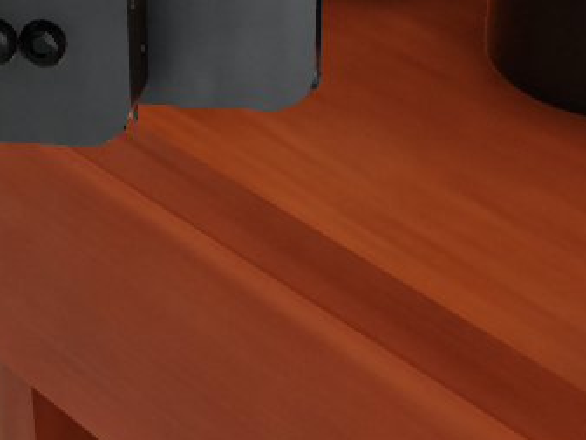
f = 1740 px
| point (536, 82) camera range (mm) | 441 |
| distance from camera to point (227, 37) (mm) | 234 |
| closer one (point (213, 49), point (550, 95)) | point (213, 49) |
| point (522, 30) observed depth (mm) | 439 |
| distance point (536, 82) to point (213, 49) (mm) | 219 |
